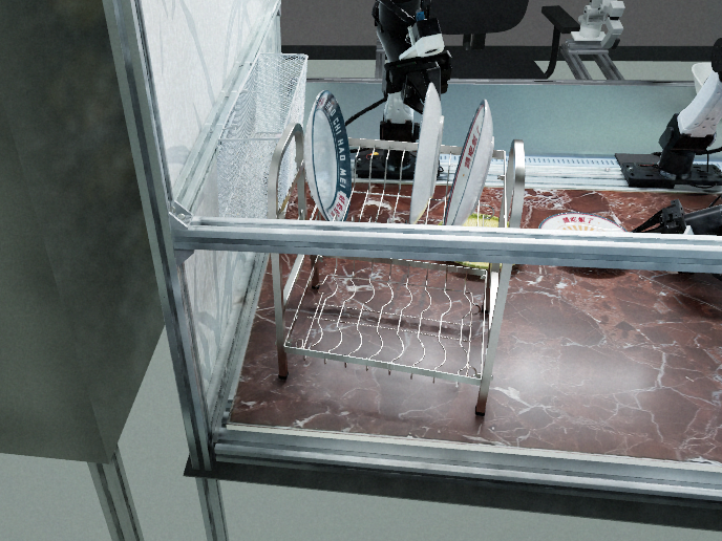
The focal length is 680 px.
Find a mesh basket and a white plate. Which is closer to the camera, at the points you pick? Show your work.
Mesh basket: pixel (249, 104), depth ~ 129.9 cm
White plate: pixel (424, 171), depth ~ 86.0 cm
Compare the depths: 86.0 < 129.9
Closer: white plate
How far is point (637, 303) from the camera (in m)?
1.209
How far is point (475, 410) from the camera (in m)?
1.021
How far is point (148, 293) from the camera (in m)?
1.227
